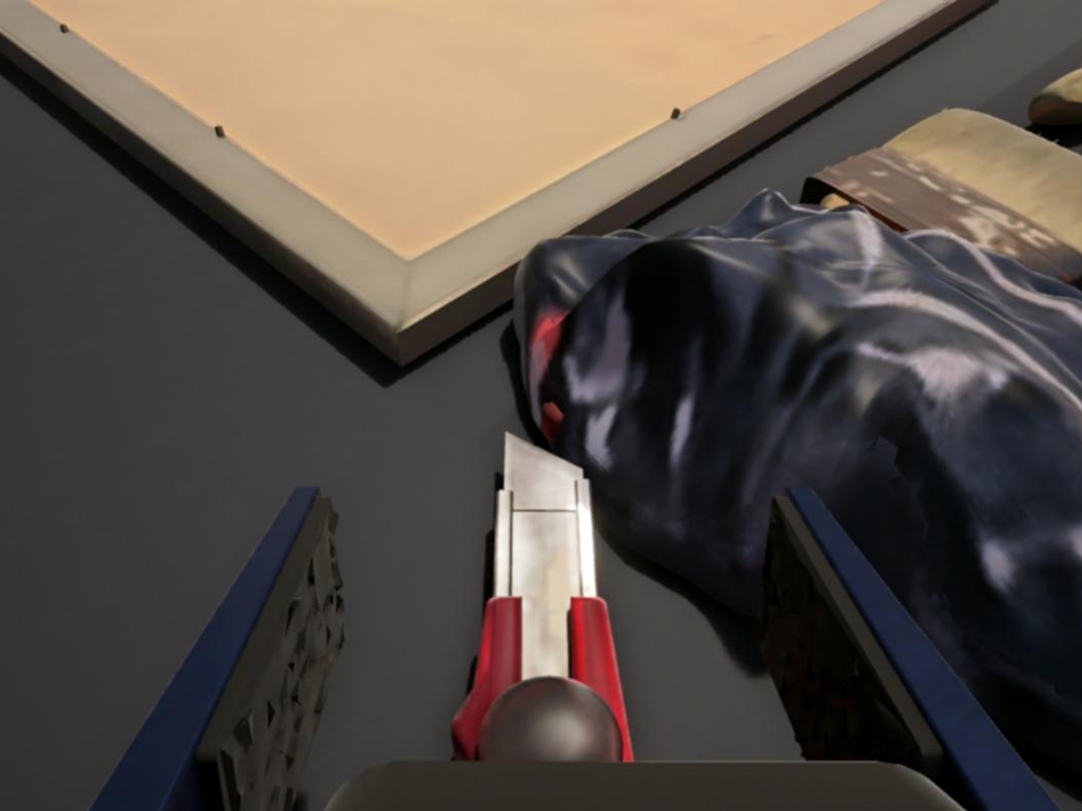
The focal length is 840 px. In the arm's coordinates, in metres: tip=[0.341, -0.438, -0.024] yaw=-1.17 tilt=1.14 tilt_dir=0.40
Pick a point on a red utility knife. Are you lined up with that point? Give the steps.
Red utility knife: at (556, 637)
Going straight down, the gripper lands at: (546, 664)
Error right in the picture ≈ 0.002 m
Error up in the picture ≈ 0.005 m
Picture right, in the arm's axes = (cos(yaw), sin(yaw)) = (cos(-1.17), sin(-1.17)) = (0.390, -0.921)
Picture up, in the arm's axes = (-sin(yaw), cos(yaw)) = (0.921, 0.390)
Move = error right × picture right + error up × picture up = 0.002 × (0.390, -0.921) + 0.005 × (0.921, 0.390) = (0.005, 0.000) m
Goal = tip + move = (0.341, -0.438) + (0.005, 0.000) = (0.346, -0.438) m
Distance to move = √(0.005² + 0.000²) = 0.005 m
Lined up (within 0.02 m)? 0.005 < 0.02, so yes
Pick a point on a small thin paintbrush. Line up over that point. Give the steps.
Small thin paintbrush: at (1065, 97)
Going straight down, the gripper lands at: (546, 664)
Error right in the picture ≈ 0.179 m
Error up in the picture ≈ 0.202 m
Picture right, in the arm's axes = (cos(yaw), sin(yaw)) = (cos(-1.17), sin(-1.17)) = (0.390, -0.921)
Picture up, in the arm's axes = (-sin(yaw), cos(yaw)) = (0.921, 0.390)
Move = error right × picture right + error up × picture up = 0.179 × (0.390, -0.921) + 0.202 × (0.921, 0.390) = (0.256, -0.086) m
Goal = tip + move = (0.341, -0.438) + (0.256, -0.086) = (0.597, -0.524) m
Distance to move = √(0.256² + (-0.086)²) = 0.270 m
Lined up before moving (within 0.02 m)? 0.270 ≥ 0.02, so no
